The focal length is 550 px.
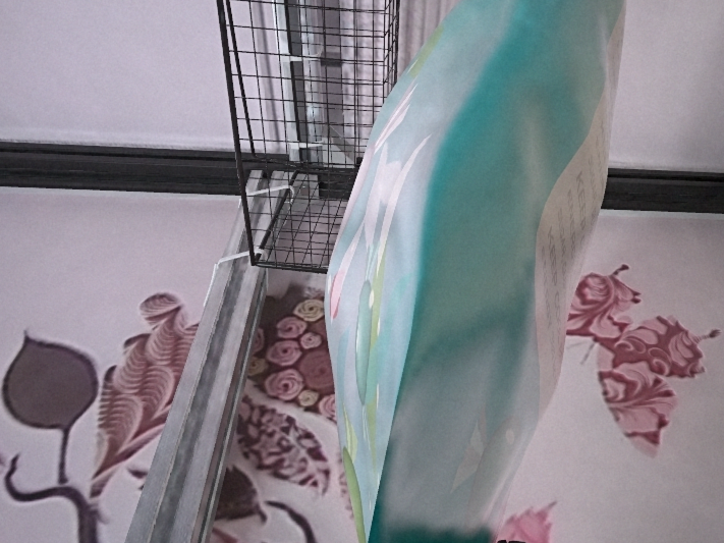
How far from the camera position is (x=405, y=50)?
477 millimetres

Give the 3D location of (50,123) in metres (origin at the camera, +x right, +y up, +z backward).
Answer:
(-0.277, 0.132, -0.538)

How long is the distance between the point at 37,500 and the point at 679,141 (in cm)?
57.9

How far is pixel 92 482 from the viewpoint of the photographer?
31.8cm

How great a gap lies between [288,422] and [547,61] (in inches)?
12.47

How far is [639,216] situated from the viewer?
20.70 inches

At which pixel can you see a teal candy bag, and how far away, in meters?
(504, 122), 0.050 meters

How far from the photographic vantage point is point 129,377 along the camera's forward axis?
0.374 m

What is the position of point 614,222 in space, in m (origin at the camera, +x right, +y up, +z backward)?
(0.249, 0.048, -0.516)

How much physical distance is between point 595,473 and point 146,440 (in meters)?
0.271

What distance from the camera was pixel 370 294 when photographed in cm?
4.8

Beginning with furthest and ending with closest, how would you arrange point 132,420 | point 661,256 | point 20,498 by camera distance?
point 661,256, point 132,420, point 20,498

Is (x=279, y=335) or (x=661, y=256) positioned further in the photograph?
(x=661, y=256)

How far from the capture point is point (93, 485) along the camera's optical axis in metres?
0.316

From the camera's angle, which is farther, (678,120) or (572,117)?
(678,120)

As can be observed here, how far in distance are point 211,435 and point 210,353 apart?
6.8cm

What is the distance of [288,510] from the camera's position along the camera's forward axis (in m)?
0.302

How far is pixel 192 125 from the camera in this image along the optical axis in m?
0.532
